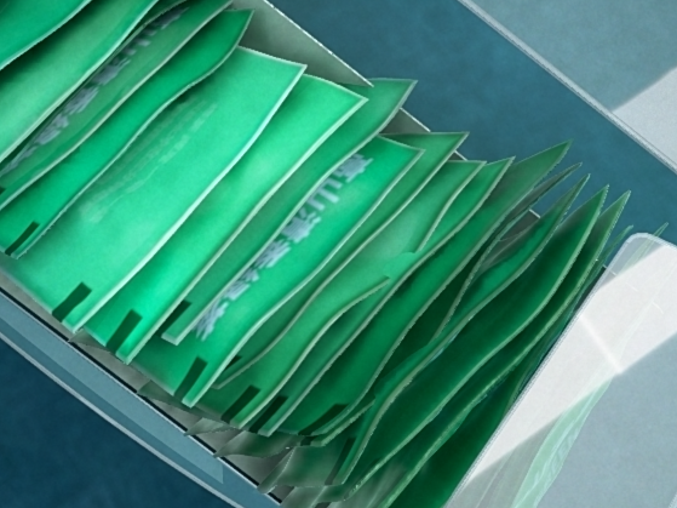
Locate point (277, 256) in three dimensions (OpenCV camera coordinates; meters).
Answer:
(-0.014, 0.001, 0.186)

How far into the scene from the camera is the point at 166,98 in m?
0.199

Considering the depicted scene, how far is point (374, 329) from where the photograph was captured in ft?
0.569

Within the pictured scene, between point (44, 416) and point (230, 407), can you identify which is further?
point (44, 416)

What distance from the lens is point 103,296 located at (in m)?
0.173

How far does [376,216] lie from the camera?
193 millimetres

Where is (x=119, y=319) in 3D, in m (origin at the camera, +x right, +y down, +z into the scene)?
(-0.048, 0.014, 0.178)

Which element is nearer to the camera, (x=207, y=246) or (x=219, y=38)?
(x=207, y=246)

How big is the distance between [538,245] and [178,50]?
10.4cm

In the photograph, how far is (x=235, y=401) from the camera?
17.4 cm

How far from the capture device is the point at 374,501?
0.163 m

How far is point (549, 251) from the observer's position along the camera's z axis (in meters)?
0.183

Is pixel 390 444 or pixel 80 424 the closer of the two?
pixel 390 444

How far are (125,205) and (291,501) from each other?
89 millimetres

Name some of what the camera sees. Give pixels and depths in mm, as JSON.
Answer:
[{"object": "green sachet", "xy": [501, 270], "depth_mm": 174}]

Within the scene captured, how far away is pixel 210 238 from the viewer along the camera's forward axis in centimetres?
18.2

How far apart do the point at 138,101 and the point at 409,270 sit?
0.081 m

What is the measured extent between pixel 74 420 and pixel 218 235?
78 millimetres
